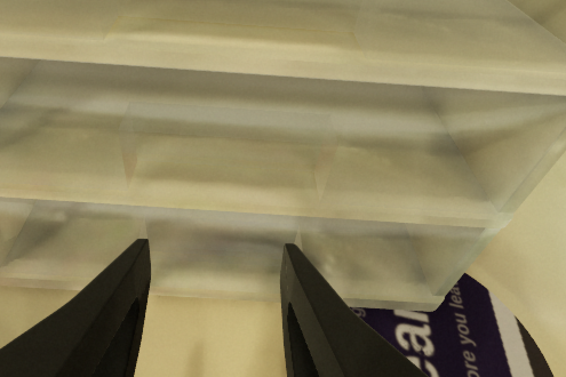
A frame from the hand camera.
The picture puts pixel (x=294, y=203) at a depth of 15 centimeters.
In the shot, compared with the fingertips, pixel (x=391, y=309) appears lower.
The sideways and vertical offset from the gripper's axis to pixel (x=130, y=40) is 3 centimeters to the left and 5 centimeters up.
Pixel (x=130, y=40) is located 7 centimeters from the end effector's fingertips.
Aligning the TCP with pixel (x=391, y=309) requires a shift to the right.
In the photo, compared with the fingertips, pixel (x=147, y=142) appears higher.
